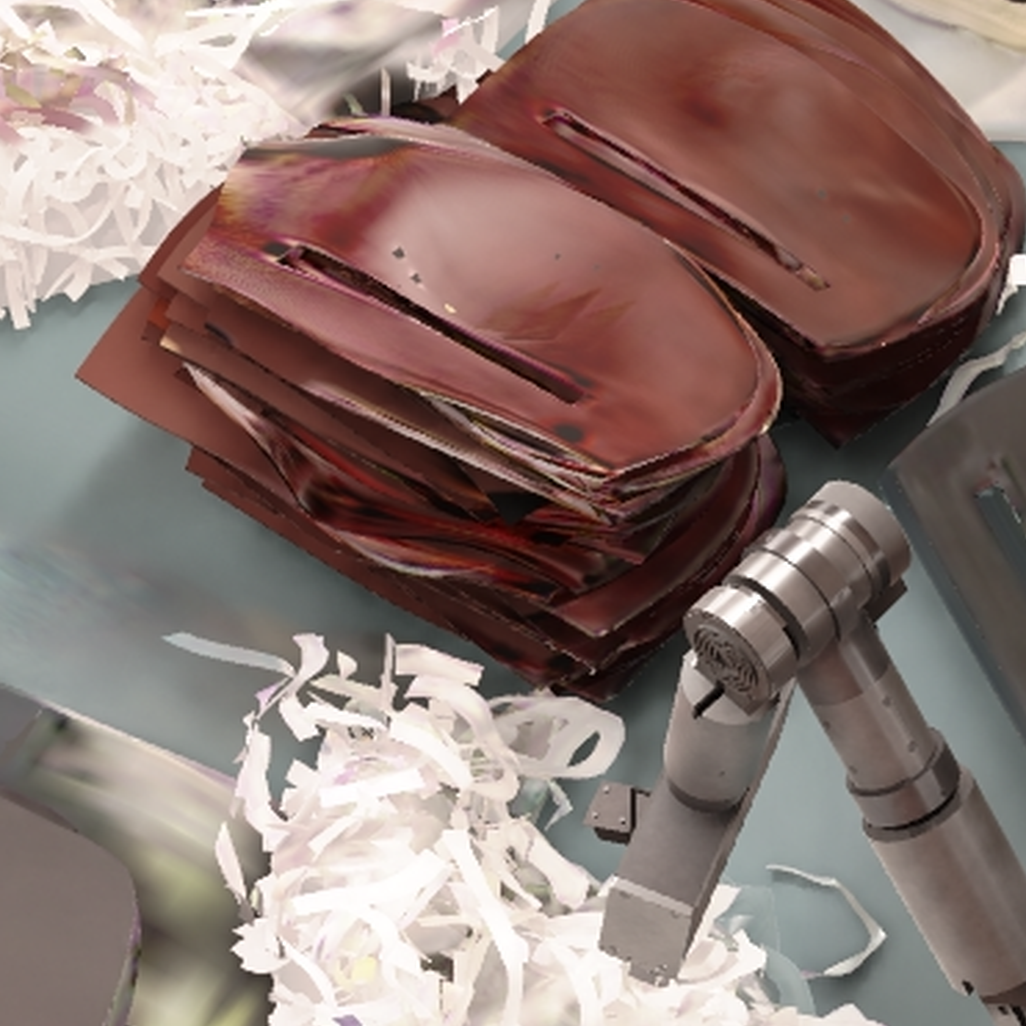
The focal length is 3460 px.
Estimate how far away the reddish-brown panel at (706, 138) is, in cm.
225.5
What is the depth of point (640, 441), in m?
1.872
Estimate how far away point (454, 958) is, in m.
1.908
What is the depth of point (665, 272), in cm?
201.0
